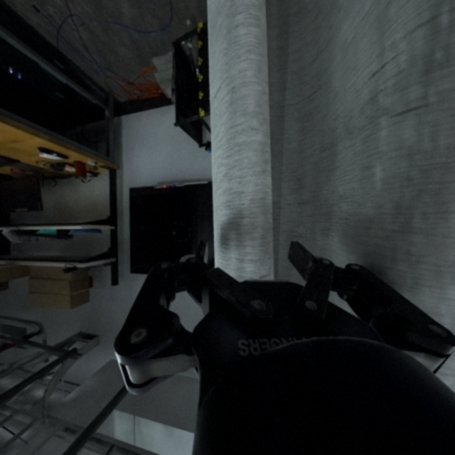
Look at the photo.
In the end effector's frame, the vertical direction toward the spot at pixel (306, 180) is up.
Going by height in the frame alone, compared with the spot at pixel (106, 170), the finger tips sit lower.
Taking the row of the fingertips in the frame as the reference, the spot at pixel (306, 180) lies above it.
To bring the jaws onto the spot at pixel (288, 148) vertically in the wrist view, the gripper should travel 10.6 cm up.
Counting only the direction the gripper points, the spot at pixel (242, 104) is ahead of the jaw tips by 1.2 cm.
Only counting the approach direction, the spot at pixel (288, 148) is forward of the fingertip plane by 8.6 cm.
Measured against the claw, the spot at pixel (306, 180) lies right.
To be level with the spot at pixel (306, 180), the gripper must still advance 5.8 cm.
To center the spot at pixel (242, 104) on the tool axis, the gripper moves 0.7 cm left and 13.2 cm up.
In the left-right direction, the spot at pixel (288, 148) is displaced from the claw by 6.9 cm right.
